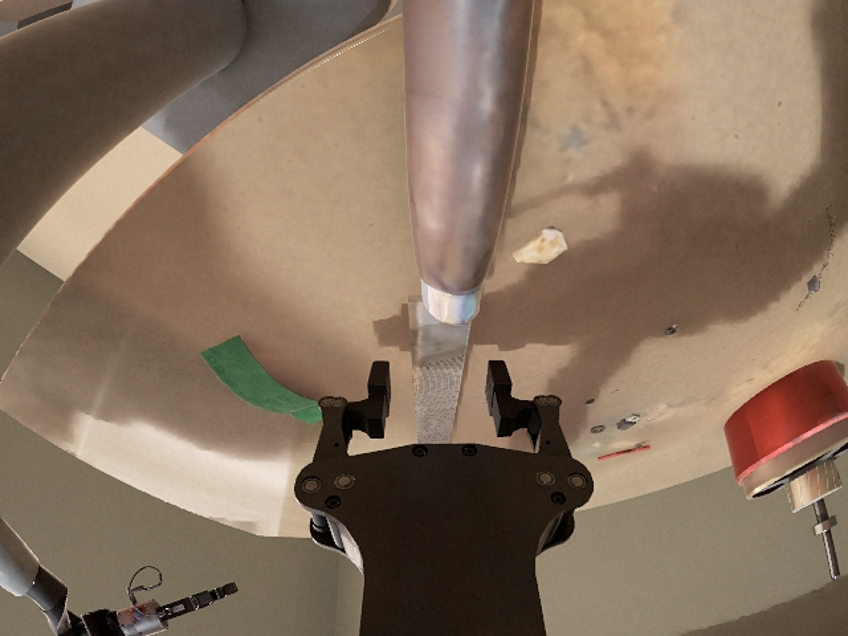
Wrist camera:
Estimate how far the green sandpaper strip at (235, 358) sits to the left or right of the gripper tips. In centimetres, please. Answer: left by 10.9
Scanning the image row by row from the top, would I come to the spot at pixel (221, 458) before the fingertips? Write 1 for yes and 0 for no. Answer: 0
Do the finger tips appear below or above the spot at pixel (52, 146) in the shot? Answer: below
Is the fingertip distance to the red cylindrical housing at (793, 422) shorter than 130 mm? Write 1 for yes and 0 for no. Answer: 0
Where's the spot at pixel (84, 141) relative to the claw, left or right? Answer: left
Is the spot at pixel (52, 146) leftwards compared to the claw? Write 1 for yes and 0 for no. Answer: 1
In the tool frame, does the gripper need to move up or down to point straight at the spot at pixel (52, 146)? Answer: up
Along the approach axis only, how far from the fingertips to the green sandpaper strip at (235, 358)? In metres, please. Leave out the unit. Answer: 0.026
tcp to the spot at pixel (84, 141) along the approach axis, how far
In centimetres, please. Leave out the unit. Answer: 12.1
